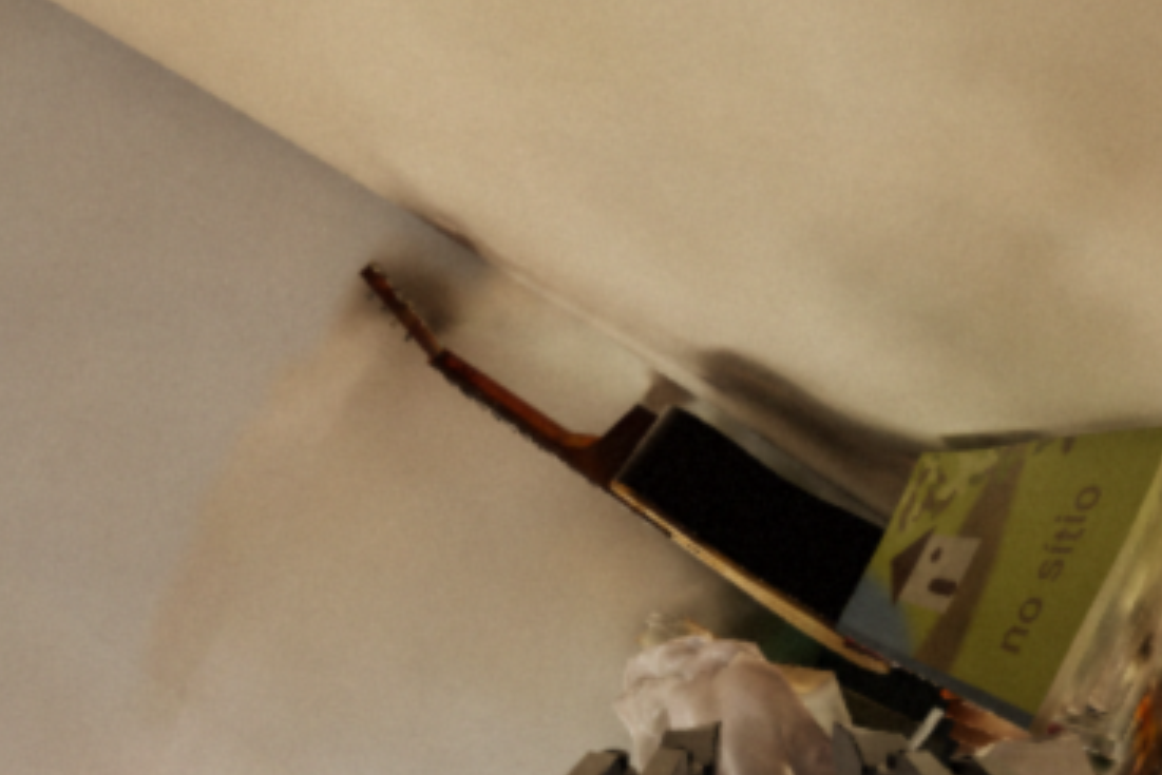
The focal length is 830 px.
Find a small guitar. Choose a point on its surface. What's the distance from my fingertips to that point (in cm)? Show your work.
Where the fingertips would meet: pixel (776, 732), depth ~ 22.7 cm
Small guitar: pixel (736, 520), depth ~ 53.5 cm
Ahead = object depth - fingertip depth = 53.5 - 22.7 = 30.8 cm
Right of the fingertips ~ 0.1 cm
Down from the fingertips ~ -4.7 cm
Straight-line distance = sqrt(ahead**2 + right**2 + down**2) = sqrt(30.8**2 + 0.1**2 + (-4.7)**2) = 31.2 cm
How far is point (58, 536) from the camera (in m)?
0.595
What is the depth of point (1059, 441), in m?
0.364
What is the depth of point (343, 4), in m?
0.352
